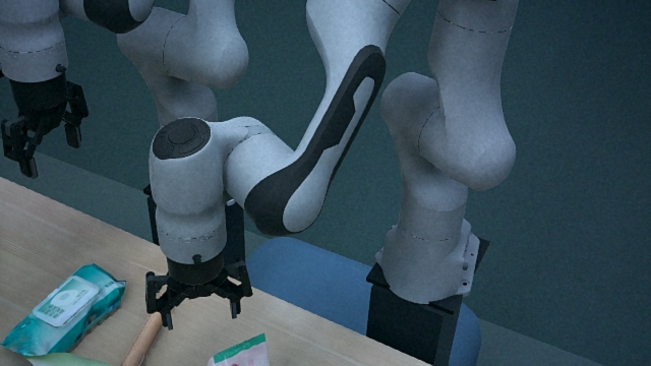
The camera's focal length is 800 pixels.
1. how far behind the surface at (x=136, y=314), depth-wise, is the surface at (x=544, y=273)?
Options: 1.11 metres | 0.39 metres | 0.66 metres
1.11 metres
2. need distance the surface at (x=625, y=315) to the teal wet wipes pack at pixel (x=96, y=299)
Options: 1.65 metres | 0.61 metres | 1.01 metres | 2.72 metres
1.65 metres
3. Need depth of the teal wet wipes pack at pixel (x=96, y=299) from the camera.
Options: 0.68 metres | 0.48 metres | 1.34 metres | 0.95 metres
1.34 metres
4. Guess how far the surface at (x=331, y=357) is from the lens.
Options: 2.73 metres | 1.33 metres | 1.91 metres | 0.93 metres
1.33 metres
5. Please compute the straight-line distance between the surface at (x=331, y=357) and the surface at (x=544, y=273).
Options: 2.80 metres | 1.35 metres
1.35 metres
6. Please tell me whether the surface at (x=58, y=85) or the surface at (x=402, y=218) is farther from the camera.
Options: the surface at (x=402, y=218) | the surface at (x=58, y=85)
the surface at (x=402, y=218)
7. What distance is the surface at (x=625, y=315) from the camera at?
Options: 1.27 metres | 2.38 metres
2.38 metres
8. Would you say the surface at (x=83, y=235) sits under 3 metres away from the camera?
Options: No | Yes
Yes
